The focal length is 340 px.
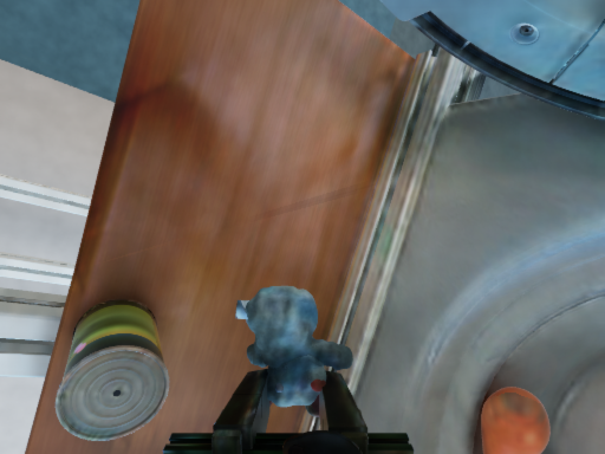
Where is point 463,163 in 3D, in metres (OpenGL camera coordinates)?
(0.098, 0.038, -0.209)

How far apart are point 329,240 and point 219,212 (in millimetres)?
84

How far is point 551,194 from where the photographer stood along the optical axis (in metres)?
0.164

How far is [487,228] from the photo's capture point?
18.7 centimetres

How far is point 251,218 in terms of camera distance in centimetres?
22.3

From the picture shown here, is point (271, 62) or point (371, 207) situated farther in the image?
point (371, 207)

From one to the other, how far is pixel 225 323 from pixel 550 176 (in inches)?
7.93

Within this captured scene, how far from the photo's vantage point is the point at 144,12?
0.177 metres

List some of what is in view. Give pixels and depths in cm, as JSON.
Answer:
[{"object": "blue stuffed toy", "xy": [275, 326], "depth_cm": 16.5}, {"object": "can", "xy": [97, 371], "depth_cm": 14.3}, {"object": "orange carrot toy", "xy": [515, 426], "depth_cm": 17.8}]

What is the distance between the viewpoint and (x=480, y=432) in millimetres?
208

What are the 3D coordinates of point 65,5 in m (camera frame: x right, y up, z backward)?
(-0.498, 0.466, -0.724)

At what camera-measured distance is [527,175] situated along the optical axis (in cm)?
17.5

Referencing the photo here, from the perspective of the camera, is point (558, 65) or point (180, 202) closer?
point (558, 65)

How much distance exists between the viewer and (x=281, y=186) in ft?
0.751

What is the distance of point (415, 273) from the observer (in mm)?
220

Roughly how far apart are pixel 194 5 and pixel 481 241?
7.94 inches

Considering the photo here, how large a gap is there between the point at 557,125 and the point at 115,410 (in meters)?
0.244
